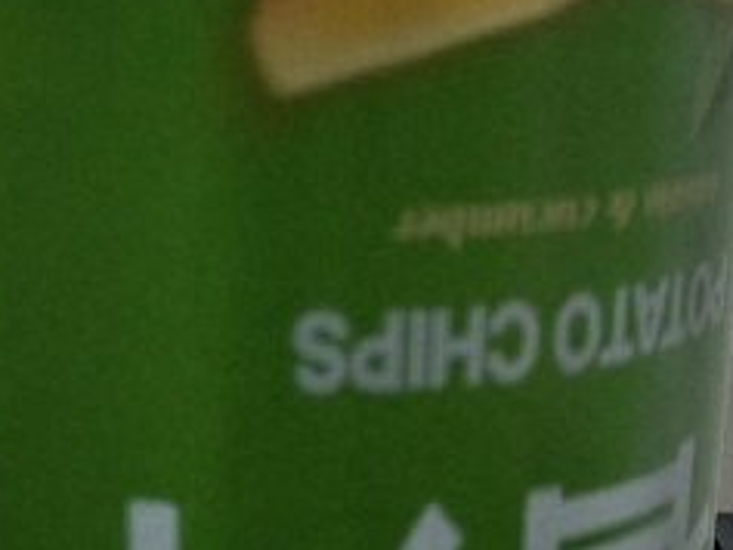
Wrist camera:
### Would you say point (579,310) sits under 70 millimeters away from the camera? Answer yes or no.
No.

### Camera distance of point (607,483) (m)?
The depth is 0.108 meters.

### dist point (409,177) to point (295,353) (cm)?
1.2 centimeters or so.

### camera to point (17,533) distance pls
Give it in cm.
I'd estimate 10.4 centimeters.

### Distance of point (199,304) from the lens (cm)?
Roughly 9.7 centimeters from the viewpoint.

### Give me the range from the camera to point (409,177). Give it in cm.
9.6 centimeters.

